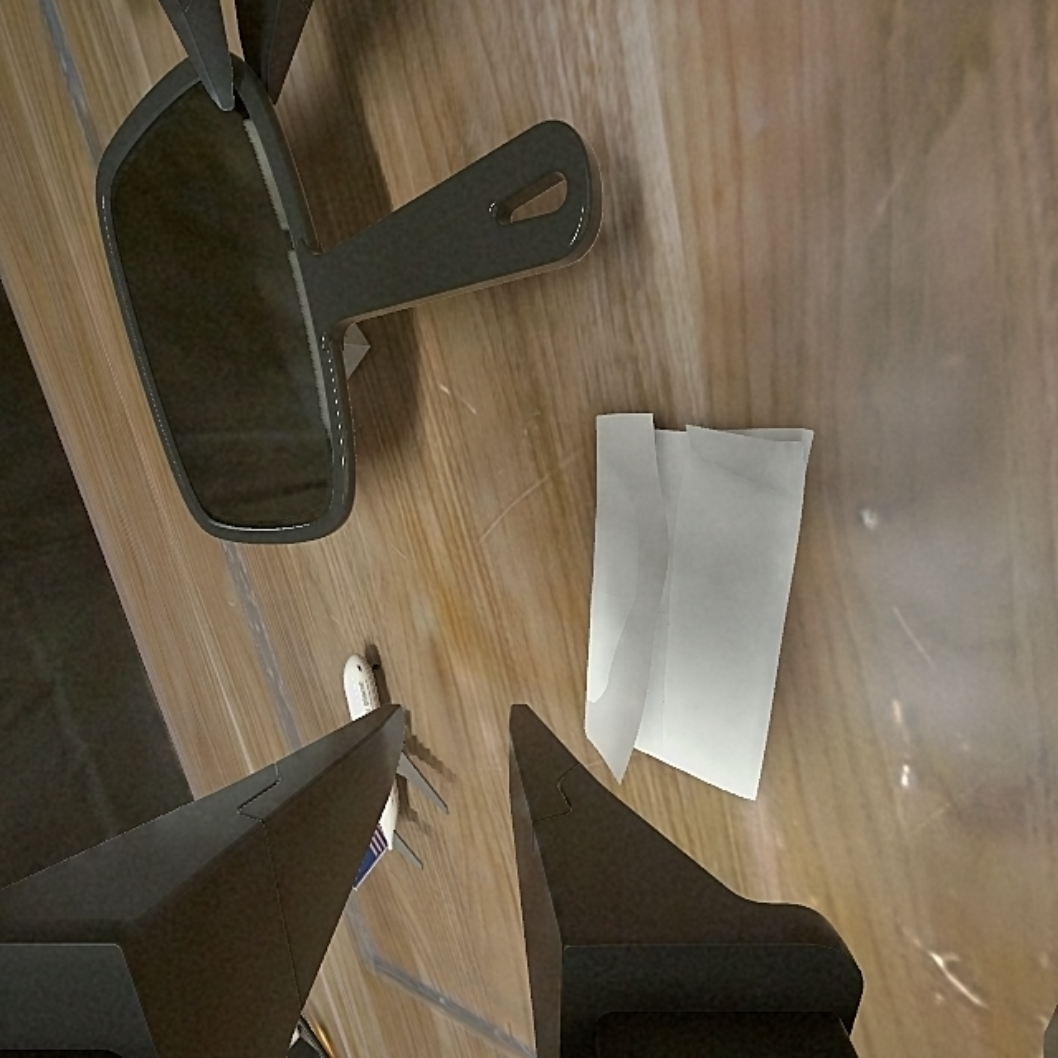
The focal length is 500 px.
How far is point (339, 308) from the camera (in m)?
0.173
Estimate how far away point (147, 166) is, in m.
0.214
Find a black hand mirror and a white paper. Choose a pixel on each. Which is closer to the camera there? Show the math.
Black hand mirror: at (253, 329), depth ≈ 20.6 cm
White paper: at (685, 566), depth ≈ 18.2 cm
Depths: 18.2 < 20.6
Answer: white paper
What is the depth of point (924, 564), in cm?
15.7
